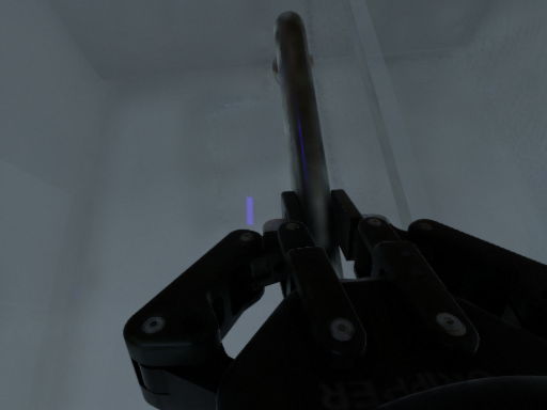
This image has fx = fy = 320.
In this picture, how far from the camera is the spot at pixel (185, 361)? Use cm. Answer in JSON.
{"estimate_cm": 7.9}
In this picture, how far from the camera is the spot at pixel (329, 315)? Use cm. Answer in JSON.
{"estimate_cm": 7.6}
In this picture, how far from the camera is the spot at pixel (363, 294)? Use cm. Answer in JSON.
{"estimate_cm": 9.3}
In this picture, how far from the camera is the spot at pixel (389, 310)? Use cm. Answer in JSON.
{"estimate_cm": 8.7}
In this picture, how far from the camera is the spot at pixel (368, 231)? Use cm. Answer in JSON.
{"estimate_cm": 12.2}
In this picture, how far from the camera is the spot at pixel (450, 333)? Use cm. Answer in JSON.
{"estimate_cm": 7.2}
